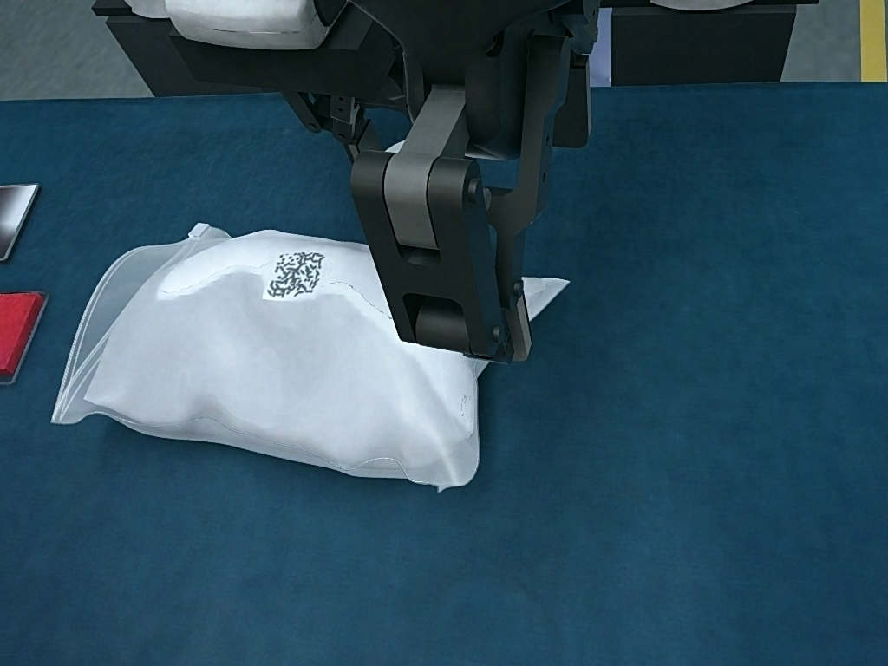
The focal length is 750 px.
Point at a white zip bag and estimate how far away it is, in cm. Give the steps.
Position in the image: (157, 346)
Opposite edges: (262, 453), (298, 252)
Apparent size = √((298 − 262)² + (453 − 252)²) = 204 px
Real size ≈ 11.6 cm
Distance from the camera = focal length × real size / apparent size = 750 × 11.6 / 204 = 42.6 cm
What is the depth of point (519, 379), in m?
0.462
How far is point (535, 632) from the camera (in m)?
0.387
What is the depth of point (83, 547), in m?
0.462
